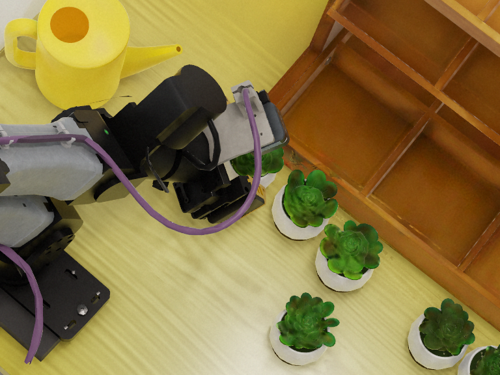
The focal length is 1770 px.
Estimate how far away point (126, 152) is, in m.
1.65
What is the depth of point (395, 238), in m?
1.83
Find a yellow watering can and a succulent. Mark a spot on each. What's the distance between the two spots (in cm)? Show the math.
Yellow watering can: pixel (81, 36), depth ≈ 188.8 cm
Succulent: pixel (437, 345), depth ≈ 176.8 cm
Gap in the image plane ≈ 48.5 cm
Depth gap = 188.8 - 176.8 = 12.0 cm
Distance = √(gap in the image plane² + depth gap²) = √(48.5² + 12.0²) = 50.0 cm
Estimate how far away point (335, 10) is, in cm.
170.4
